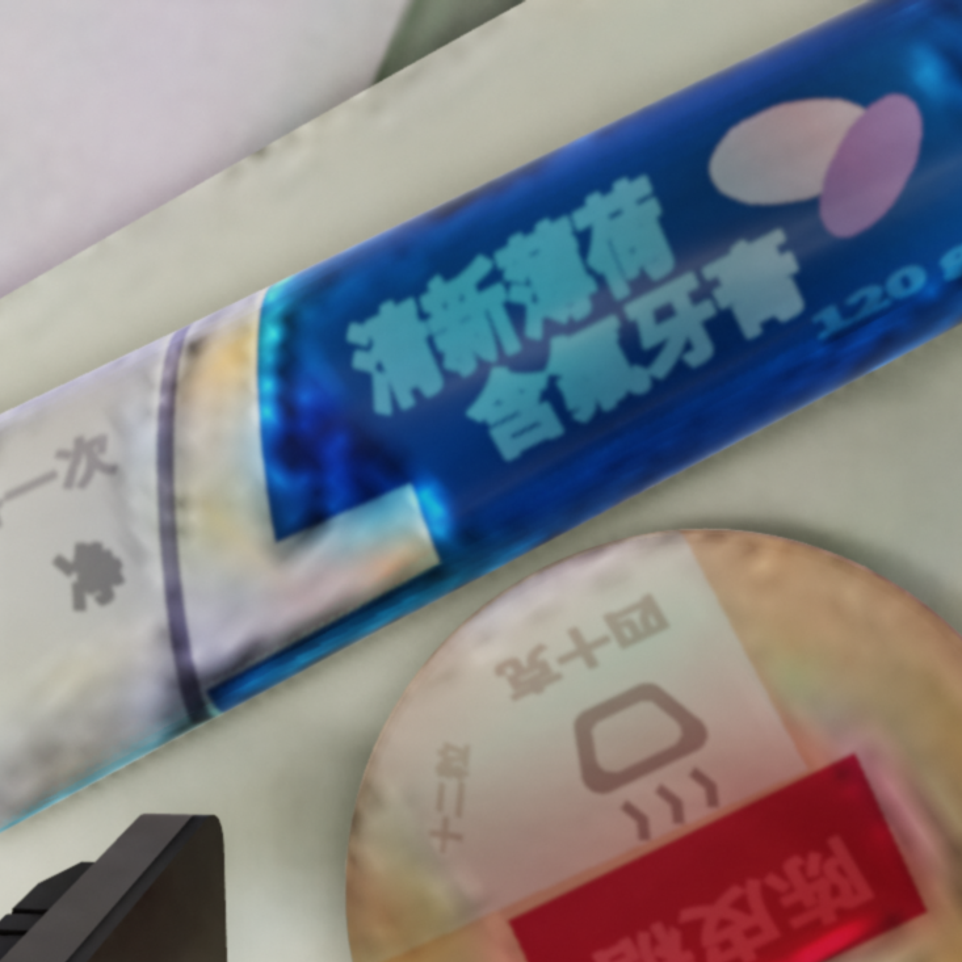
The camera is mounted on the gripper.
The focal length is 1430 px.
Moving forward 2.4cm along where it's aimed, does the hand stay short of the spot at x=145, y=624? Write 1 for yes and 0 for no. 0
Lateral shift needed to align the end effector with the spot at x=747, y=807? Right 1cm
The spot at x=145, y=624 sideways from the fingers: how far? Left 6cm
